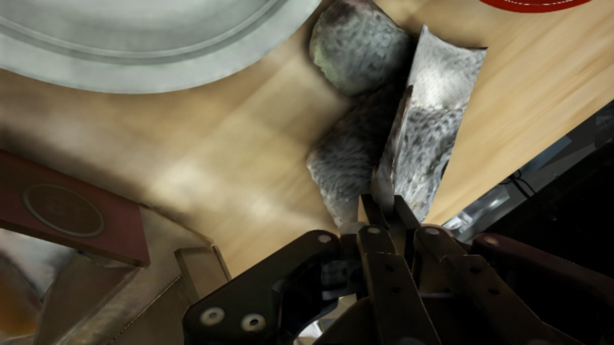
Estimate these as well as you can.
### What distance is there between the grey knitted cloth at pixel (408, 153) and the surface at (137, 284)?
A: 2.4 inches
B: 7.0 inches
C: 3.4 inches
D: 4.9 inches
B

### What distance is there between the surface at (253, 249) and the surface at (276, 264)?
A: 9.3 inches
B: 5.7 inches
B

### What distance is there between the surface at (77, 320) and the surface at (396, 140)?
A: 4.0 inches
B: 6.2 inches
B

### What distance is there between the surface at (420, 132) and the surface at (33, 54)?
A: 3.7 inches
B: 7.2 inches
B

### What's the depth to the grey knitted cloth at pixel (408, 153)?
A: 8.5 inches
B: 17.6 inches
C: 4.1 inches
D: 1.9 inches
A

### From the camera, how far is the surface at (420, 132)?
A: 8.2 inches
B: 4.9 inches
A

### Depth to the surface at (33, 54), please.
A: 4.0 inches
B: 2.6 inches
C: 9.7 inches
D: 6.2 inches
A

